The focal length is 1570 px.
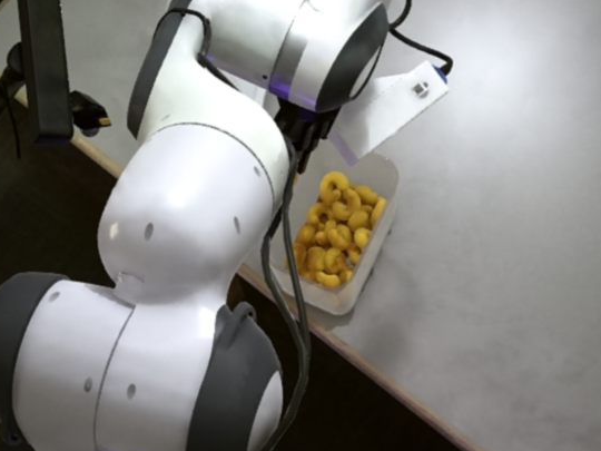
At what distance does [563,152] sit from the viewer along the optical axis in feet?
5.951

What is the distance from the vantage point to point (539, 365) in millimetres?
1750

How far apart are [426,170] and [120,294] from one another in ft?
2.644

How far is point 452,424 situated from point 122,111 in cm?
53.3

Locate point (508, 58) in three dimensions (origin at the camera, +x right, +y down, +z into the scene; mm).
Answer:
(244, -196, 1849)

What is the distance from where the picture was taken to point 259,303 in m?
2.566

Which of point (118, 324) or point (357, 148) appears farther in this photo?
point (357, 148)

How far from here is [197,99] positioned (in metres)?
1.156

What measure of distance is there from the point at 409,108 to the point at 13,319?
0.544 m

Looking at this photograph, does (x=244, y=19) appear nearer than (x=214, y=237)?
No

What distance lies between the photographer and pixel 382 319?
177.6 centimetres

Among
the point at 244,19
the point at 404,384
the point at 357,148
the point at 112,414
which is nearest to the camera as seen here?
the point at 112,414

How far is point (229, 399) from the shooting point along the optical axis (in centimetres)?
103.0

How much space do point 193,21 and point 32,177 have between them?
142.6 centimetres

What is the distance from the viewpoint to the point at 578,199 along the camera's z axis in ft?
5.898

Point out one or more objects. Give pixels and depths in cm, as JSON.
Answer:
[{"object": "puff", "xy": [326, 180], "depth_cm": 176.9}]

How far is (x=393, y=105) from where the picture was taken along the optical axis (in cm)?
147.3

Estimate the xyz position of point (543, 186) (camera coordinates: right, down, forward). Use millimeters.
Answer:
(279, -45, 1805)
